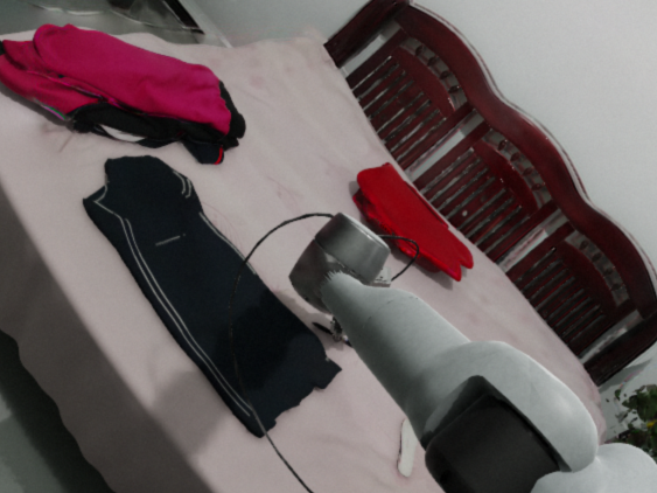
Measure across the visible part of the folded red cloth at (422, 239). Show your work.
Actual size ≈ 45.3 cm
Endpoints: (359, 171), (460, 280)
Size in the image = √((460 − 359)² + (280 − 171)²) = 149 px
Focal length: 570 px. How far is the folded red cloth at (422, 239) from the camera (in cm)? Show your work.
Distance from the camera = focal length × actual size ÷ size in the image = 570 × 45.3 ÷ 149 = 173.3 cm
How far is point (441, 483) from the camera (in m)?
0.380
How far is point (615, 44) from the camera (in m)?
1.865
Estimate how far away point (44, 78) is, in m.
1.022
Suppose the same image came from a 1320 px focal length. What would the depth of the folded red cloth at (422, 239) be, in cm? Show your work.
Distance from the camera = focal length × actual size ÷ size in the image = 1320 × 45.3 ÷ 149 = 401.3 cm
